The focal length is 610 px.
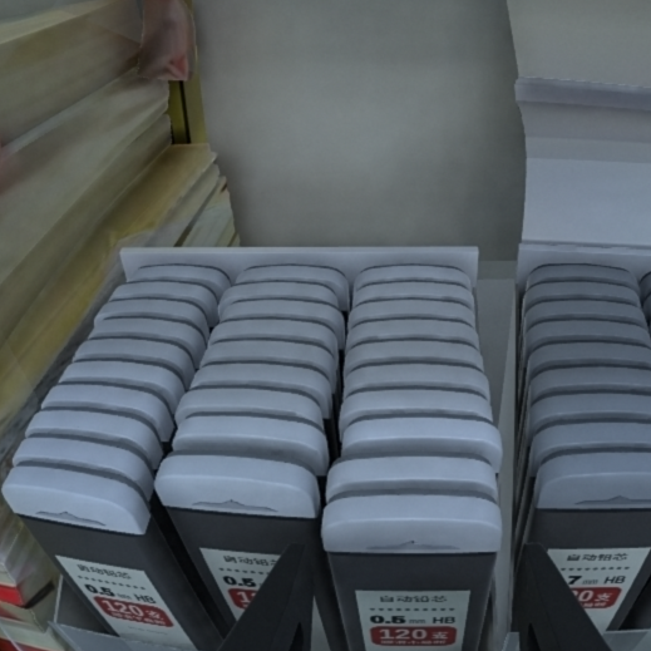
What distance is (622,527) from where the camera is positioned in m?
0.114

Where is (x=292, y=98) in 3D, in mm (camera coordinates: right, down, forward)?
(-21, -129, 335)

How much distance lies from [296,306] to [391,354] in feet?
0.102

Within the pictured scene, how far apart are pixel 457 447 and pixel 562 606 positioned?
4.1 centimetres

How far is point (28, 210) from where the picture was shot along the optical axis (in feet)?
0.569

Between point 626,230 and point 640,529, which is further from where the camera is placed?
point 626,230

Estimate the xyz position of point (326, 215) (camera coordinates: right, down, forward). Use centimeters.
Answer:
(0.0, -6.9, 37.9)

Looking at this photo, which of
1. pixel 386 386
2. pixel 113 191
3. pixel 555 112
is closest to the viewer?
pixel 386 386

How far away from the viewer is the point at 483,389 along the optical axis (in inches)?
5.20

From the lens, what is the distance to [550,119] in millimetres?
202

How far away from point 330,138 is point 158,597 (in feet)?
0.913

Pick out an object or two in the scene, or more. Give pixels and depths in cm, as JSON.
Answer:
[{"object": "pencil lead case", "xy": [385, 538], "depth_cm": 10.8}]

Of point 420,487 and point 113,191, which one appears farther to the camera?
point 113,191

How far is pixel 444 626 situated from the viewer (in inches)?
5.07

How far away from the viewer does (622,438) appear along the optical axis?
0.365 ft

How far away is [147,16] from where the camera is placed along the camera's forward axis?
249 mm

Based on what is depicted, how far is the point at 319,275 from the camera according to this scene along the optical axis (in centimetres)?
17.0

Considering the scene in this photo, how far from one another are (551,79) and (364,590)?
0.651ft
